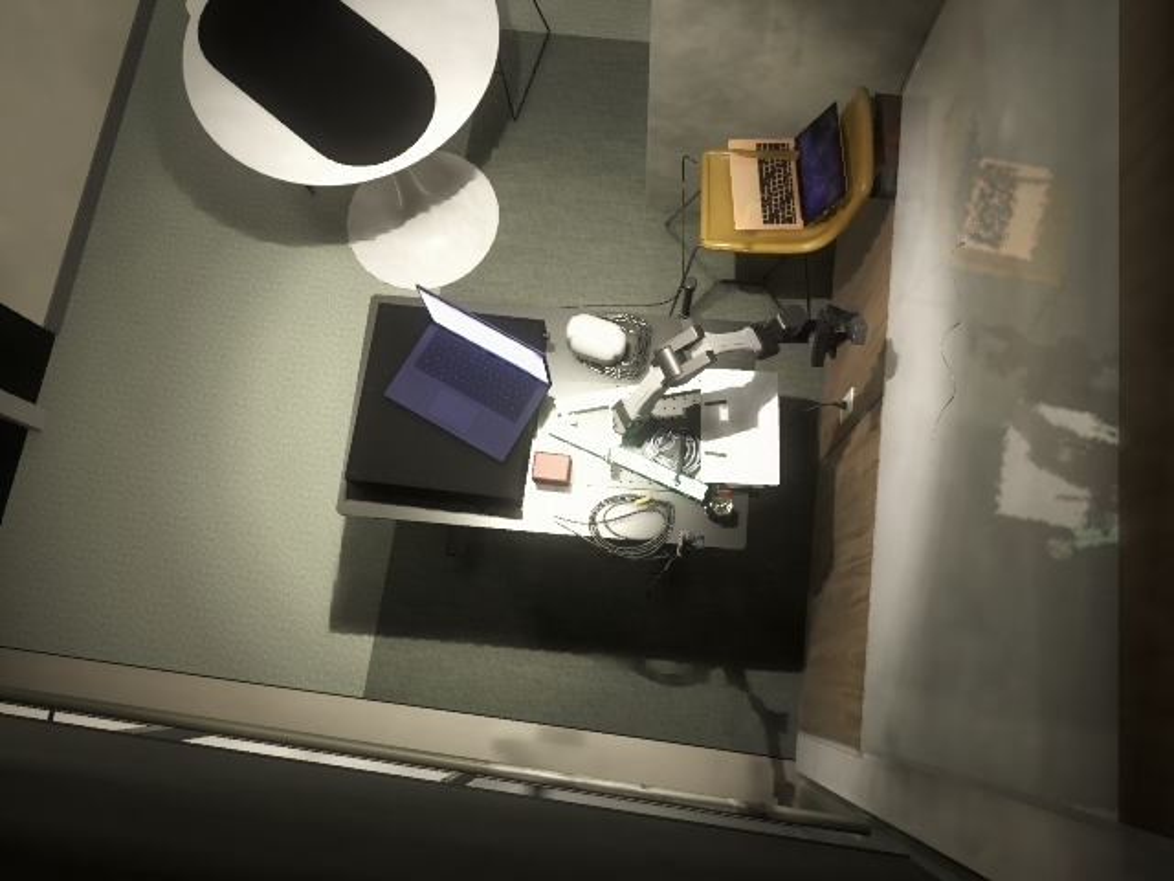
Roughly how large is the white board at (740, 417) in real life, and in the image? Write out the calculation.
Real size ~ 29.9 cm
Endpoints: (740, 370), (740, 484)
Size in pixels = 484 - 370 = 114 px
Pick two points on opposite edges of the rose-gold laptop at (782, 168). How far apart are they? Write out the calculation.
Real size ~ 34.5 cm
Endpoints: (730, 175), (843, 162)
Size in pixels = sqrt((843 - 730)**2 + (175 - 162)**2) = 114 px
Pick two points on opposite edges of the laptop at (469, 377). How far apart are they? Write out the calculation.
Real size ~ 35.6 cm
Endpoints: (414, 346), (533, 414)
Size in pixels = sqrt((533 - 414)**2 + (414 - 346)**2) = 137 px
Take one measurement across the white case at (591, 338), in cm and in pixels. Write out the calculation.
Real size ~ 15.8 cm
Endpoints: (566, 332), (625, 347)
Size in pixels = sqrt((625 - 566)**2 + (347 - 332)**2) = 61 px
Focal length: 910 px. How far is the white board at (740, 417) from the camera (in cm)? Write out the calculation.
Depth = focal length * real size / size in pixels = 910 * 29.9 / 114 = 238.7 cm
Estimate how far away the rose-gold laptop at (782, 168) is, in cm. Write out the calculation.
Depth = focal length * real size / size in pixels = 910 * 34.5 / 114 = 275.4 cm
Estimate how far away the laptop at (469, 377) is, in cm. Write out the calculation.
Depth = focal length * real size / size in pixels = 910 * 35.6 / 137 = 236.5 cm
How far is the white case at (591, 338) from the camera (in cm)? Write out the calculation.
Depth = focal length * real size / size in pixels = 910 * 15.8 / 61 = 235.7 cm
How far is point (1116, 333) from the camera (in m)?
1.20
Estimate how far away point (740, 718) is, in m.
3.11
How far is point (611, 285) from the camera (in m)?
3.52
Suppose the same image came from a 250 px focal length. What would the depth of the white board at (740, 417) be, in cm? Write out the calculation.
Depth = focal length * real size / size in pixels = 250 * 29.9 / 114 = 65.6 cm
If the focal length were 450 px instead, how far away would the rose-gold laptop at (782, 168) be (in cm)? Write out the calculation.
Depth = focal length * real size / size in pixels = 450 * 34.5 / 114 = 136.2 cm
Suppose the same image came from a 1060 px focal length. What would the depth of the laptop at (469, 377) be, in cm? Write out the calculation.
Depth = focal length * real size / size in pixels = 1060 * 35.6 / 137 = 275.4 cm
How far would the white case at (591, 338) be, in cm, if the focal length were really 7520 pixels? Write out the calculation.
Depth = focal length * real size / size in pixels = 7520 * 15.8 / 61 = 1947.8 cm
